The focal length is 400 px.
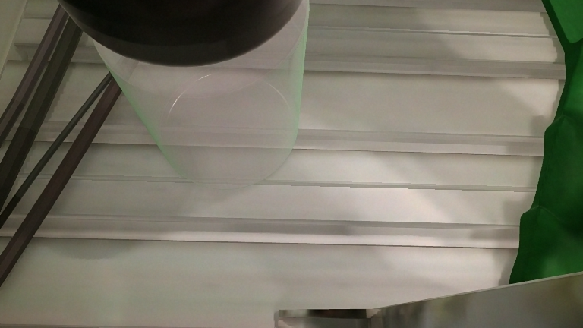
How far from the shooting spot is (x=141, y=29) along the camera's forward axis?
3.03 inches

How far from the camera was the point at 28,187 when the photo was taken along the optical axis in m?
0.174

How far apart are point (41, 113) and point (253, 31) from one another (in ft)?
0.455

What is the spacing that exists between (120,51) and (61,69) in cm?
12.0

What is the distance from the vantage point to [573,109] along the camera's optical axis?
0.189 meters

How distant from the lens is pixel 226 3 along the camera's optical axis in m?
0.076

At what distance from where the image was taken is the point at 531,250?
0.528 feet

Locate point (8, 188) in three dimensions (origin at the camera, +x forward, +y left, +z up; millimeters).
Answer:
(168, 120, -10)

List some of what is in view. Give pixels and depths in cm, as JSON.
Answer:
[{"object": "dark cable", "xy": [61, 61], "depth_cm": 18.4}]

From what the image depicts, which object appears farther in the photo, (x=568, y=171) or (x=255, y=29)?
(x=568, y=171)

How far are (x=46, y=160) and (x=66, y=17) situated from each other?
2.95 inches

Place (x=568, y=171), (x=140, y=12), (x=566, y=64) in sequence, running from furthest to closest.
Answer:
(x=566, y=64) → (x=568, y=171) → (x=140, y=12)

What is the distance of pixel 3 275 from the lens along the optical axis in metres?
0.157

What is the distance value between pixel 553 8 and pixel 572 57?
0.034 meters

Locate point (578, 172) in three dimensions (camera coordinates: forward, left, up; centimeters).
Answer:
(17.5, -12.7, -0.4)

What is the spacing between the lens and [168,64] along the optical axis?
0.089m

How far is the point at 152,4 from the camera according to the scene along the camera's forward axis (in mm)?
73

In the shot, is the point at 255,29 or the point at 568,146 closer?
the point at 255,29
